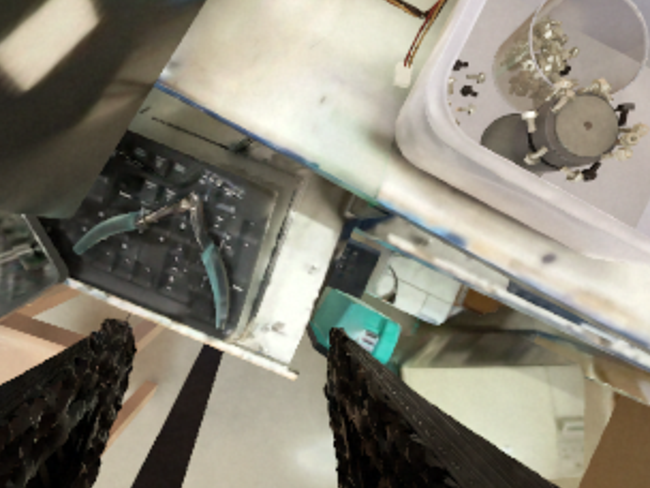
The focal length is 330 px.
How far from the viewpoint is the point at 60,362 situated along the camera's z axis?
5.8 centimetres

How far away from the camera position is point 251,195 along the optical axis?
27.8 centimetres

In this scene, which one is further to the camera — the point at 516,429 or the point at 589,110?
the point at 516,429

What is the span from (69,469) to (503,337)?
3.937ft

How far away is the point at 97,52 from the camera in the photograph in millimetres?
140

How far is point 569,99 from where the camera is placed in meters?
0.196

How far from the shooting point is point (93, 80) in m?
0.147

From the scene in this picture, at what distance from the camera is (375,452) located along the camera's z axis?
0.067 m

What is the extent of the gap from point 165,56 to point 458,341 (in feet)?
3.409

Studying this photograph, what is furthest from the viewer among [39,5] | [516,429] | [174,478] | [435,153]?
[516,429]

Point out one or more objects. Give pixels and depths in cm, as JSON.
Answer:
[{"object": "teal handled pliers", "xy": [110, 227], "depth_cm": 24.4}]

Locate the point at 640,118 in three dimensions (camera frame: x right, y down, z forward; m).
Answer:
(0.204, -0.088, 0.269)

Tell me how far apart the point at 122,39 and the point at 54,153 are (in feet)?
0.232

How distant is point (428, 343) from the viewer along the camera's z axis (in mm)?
1018

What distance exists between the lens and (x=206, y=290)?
282mm

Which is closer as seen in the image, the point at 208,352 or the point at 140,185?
the point at 140,185

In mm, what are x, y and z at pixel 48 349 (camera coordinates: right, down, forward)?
(-469, 176, 487)

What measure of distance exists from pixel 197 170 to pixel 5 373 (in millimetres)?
548
